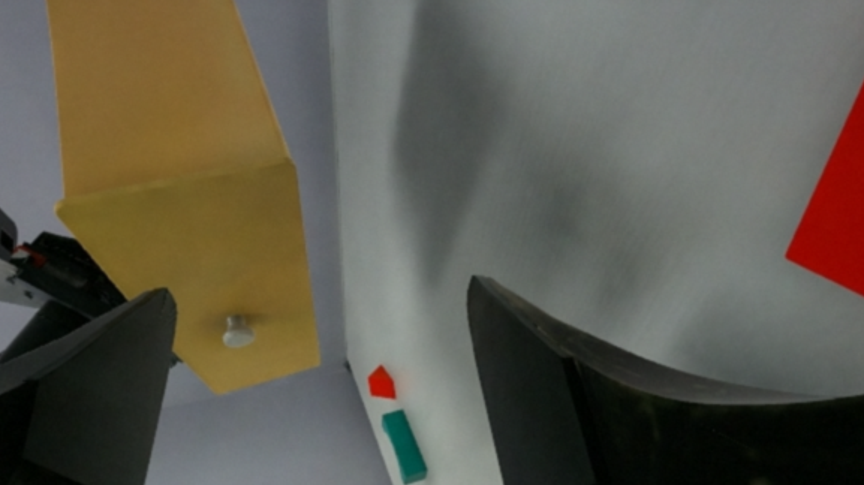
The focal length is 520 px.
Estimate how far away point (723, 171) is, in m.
0.14
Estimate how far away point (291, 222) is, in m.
0.18
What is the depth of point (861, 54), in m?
0.10
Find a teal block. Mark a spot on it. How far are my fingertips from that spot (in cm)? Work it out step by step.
Where the fingertips would meet: at (319, 277), depth ≈ 14.1 cm
Teal block: at (409, 473), depth ≈ 53.1 cm
Ahead = object depth - fingertip depth = 53.1 - 14.1 = 39.0 cm
Right of the fingertips ≈ 5.9 cm
Down from the fingertips ≈ 17.1 cm
Total distance = sqrt(ahead^2 + right^2 + down^2) = sqrt(39.0^2 + 5.9^2 + 17.1^2) = 43.0 cm
